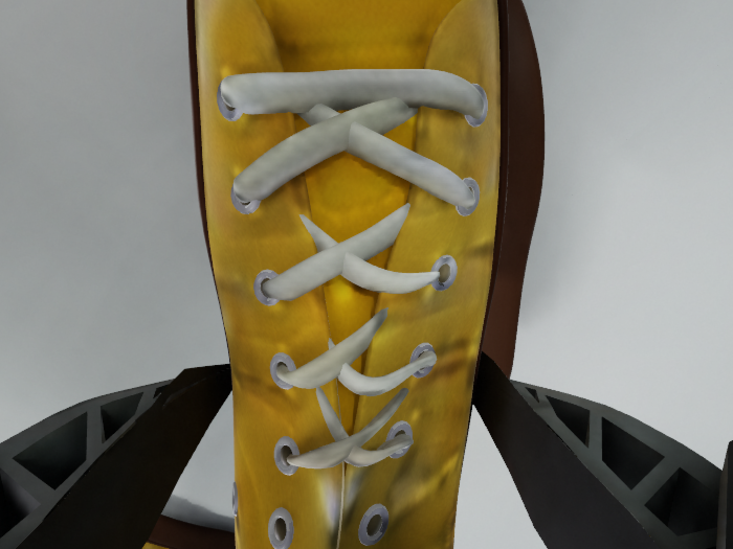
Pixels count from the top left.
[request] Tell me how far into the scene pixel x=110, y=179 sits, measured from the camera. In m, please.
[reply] 0.275m
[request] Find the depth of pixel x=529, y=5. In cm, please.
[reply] 22.1cm
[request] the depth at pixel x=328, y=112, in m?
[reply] 0.073m
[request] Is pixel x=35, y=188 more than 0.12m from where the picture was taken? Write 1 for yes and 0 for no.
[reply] 1
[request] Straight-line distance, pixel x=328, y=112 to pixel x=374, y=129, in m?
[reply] 0.009m
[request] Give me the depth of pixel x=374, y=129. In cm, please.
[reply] 7.5cm
